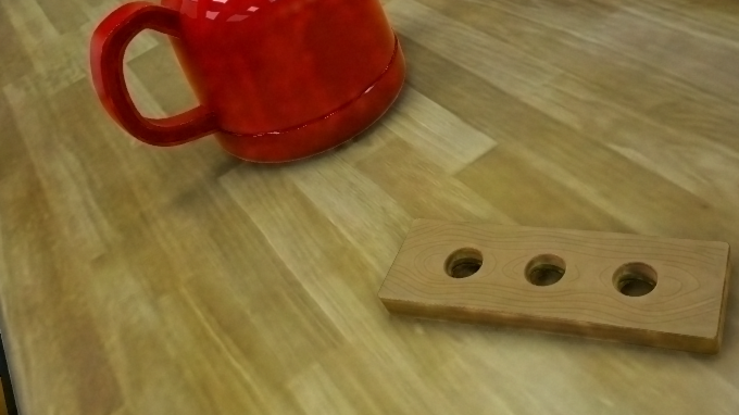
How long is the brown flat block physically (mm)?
Approximately 115 millimetres.
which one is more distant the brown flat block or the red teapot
The red teapot.
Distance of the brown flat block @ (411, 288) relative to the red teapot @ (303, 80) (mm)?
Approximately 124 millimetres.
